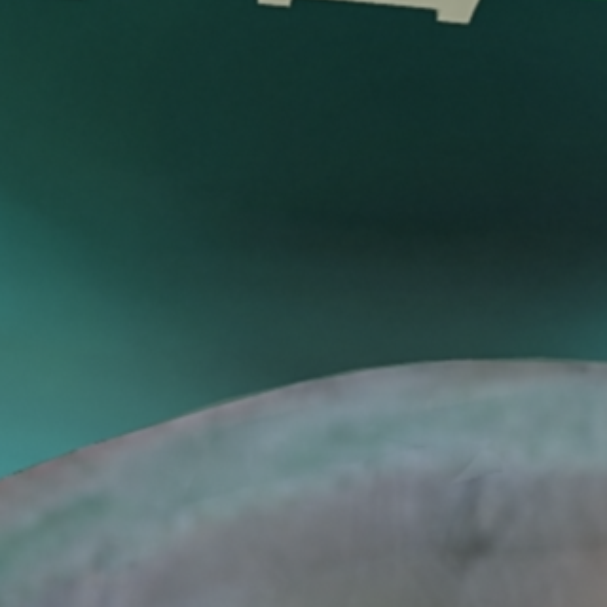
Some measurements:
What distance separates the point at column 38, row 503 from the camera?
It's 11.6cm away.
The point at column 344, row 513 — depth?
It's 12.5cm away.
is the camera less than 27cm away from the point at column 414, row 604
Yes.
